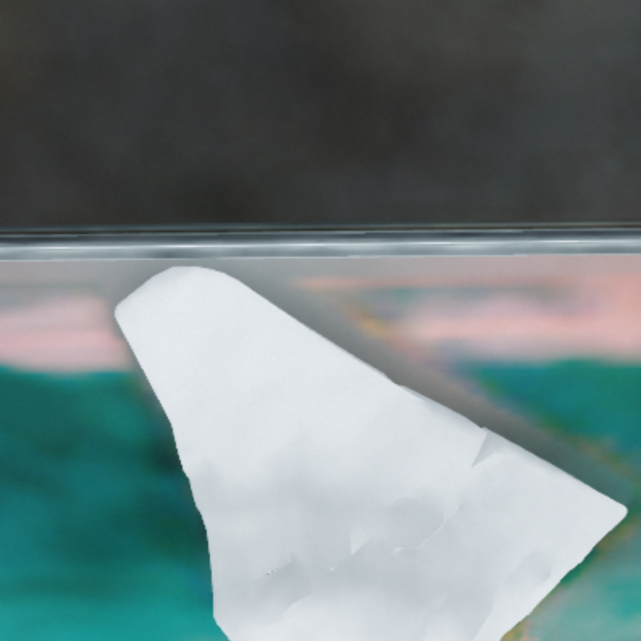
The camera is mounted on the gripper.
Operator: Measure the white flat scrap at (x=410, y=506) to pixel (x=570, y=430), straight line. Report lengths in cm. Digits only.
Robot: 3
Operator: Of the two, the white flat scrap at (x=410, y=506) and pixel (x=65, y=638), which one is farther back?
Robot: pixel (x=65, y=638)
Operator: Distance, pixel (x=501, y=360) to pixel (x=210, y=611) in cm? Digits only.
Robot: 9
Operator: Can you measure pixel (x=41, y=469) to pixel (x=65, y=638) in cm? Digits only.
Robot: 6
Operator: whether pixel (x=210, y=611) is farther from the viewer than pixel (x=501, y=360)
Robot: Yes
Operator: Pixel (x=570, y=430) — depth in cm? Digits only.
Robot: 10
